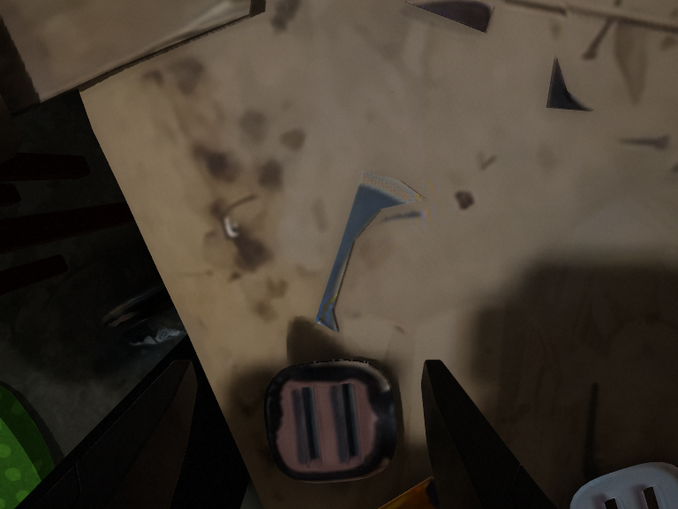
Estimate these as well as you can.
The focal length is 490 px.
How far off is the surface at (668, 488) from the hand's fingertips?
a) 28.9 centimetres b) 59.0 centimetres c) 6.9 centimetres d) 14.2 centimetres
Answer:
d) 14.2 centimetres
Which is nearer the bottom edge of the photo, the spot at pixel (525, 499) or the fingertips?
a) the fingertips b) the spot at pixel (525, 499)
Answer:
b) the spot at pixel (525, 499)
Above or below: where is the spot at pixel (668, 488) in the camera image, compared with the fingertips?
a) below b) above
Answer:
a) below
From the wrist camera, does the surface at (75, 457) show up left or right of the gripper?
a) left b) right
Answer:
a) left
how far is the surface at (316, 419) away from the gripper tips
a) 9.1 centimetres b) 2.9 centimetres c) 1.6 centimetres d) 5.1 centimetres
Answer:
d) 5.1 centimetres
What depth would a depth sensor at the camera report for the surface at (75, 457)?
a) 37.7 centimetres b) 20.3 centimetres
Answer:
a) 37.7 centimetres
